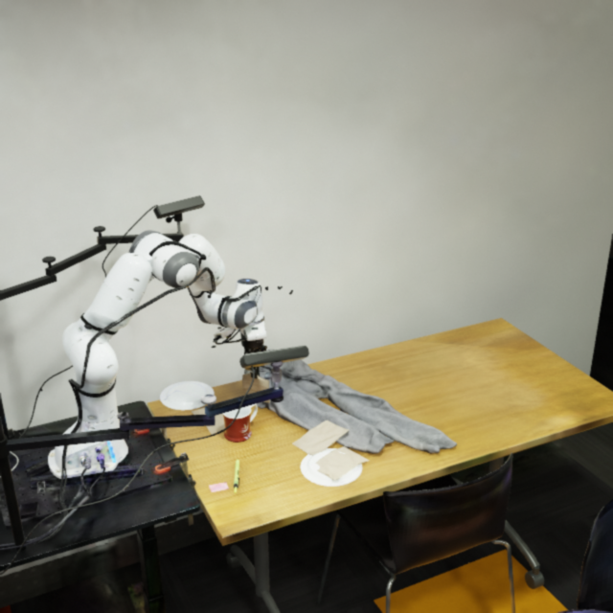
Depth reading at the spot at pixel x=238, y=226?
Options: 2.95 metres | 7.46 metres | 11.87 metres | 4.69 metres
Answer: 2.95 metres
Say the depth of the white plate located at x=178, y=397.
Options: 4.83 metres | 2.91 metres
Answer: 2.91 metres
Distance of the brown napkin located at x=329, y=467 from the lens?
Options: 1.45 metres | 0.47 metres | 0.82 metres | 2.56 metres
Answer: 2.56 metres
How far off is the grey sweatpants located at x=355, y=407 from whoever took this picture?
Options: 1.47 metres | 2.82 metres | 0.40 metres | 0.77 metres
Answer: 2.82 metres
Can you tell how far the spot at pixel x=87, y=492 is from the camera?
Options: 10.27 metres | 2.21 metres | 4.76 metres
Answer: 2.21 metres
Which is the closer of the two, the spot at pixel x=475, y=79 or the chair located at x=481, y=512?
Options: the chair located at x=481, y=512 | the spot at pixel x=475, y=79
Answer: the chair located at x=481, y=512
